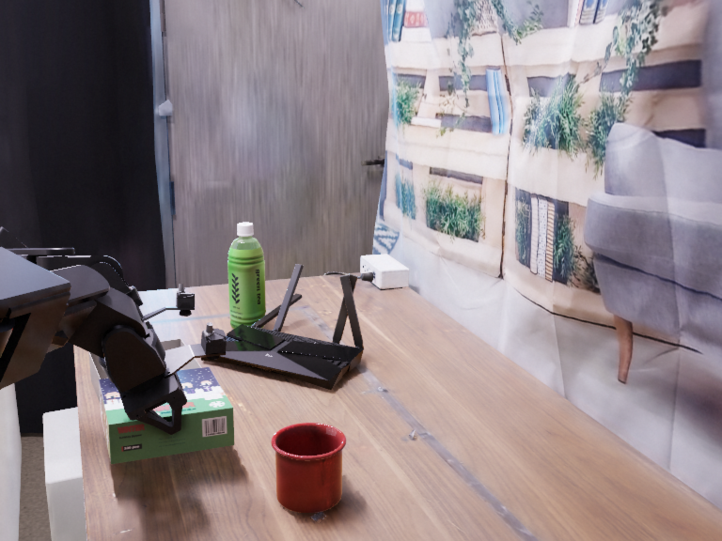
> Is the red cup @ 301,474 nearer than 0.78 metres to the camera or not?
No
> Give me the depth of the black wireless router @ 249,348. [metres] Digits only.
1.45
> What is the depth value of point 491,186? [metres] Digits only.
1.56
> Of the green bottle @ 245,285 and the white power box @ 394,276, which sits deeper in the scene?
white power box
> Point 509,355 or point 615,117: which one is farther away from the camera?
point 509,355
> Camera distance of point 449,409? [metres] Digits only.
1.29
